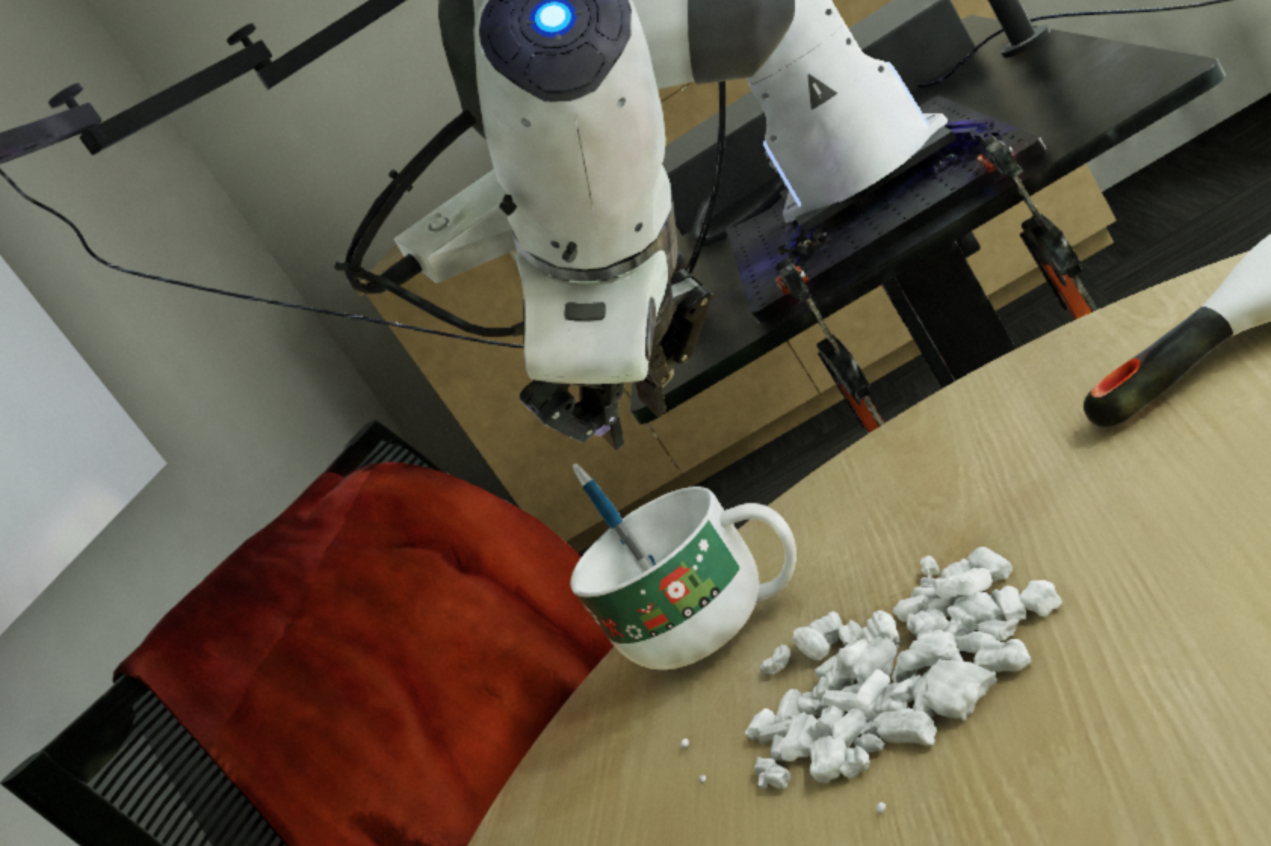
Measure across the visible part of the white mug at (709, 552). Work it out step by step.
Actual size ~ 14.3 cm
Endpoints: (604, 634), (769, 507)
Apparent size = sqrt((769 - 604)**2 + (634 - 507)**2) = 208 px
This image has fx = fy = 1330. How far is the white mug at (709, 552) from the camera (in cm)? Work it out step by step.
Distance from the camera = focal length * actual size / apparent size = 1330 * 14.3 / 208 = 91.4 cm
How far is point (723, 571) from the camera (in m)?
0.895
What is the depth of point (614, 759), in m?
0.880
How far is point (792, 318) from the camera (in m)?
1.209
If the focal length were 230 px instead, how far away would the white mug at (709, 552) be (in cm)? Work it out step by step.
Distance from the camera = focal length * actual size / apparent size = 230 * 14.3 / 208 = 15.8 cm
